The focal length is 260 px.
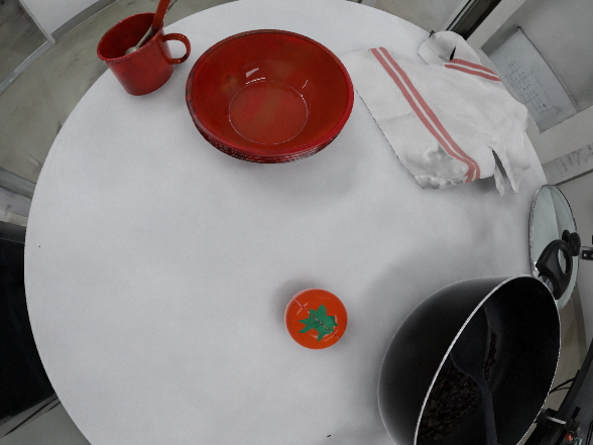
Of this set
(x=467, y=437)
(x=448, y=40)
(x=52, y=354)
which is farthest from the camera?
(x=448, y=40)

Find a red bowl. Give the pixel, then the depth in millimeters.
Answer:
[252, 86], 274 millimeters

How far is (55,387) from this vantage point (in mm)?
193

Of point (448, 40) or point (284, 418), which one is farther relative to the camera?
point (448, 40)

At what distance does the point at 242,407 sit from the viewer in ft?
0.76

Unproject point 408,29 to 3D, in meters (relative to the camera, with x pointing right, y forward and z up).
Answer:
(0.209, 0.366, 0.355)

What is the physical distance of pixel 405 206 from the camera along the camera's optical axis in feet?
0.97

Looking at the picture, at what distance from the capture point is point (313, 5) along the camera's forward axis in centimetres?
34.3

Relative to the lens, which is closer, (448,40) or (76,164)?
(76,164)

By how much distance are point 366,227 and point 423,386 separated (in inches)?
6.87

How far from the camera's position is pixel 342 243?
10.95 inches

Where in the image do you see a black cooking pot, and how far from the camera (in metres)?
(417, 343), 0.208 metres

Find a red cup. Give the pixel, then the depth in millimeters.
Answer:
[138, 66], 223 millimeters

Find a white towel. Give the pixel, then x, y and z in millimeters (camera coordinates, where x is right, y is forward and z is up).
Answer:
(432, 117), at (186, 310, 144)

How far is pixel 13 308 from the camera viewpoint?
26.9 cm

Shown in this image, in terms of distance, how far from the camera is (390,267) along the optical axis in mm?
282

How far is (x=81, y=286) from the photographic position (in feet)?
0.74

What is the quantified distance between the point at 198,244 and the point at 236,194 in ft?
0.22

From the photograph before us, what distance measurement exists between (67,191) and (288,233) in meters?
0.29

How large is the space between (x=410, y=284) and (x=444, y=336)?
10.3 centimetres

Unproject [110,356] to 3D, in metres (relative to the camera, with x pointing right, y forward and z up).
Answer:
(-0.210, 0.219, -0.151)
